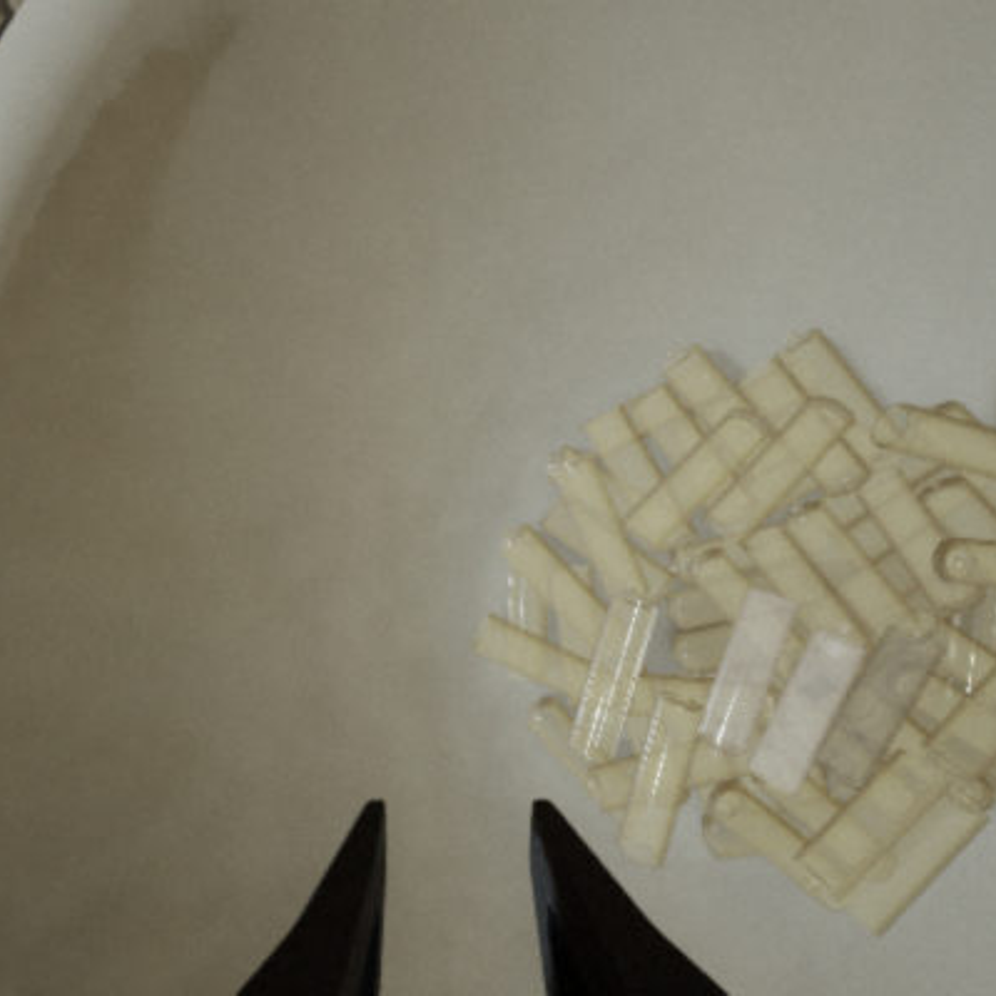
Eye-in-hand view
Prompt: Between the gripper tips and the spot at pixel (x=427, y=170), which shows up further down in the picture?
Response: the gripper tips

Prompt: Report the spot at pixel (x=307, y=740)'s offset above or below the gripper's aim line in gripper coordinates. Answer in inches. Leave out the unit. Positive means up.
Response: -0.9

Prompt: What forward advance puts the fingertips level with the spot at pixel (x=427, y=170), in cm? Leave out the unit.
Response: 7.4

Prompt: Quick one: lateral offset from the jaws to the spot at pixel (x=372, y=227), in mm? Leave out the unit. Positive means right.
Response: -19

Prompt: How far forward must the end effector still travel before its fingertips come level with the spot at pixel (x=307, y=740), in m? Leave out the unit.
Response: 0.050

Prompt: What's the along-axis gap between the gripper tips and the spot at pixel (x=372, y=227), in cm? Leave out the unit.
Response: 7.0

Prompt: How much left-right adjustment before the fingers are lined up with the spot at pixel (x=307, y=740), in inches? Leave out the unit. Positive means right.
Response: -1.5

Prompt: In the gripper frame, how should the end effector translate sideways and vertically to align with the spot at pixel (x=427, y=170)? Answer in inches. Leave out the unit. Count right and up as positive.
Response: (-0.2, 4.8)

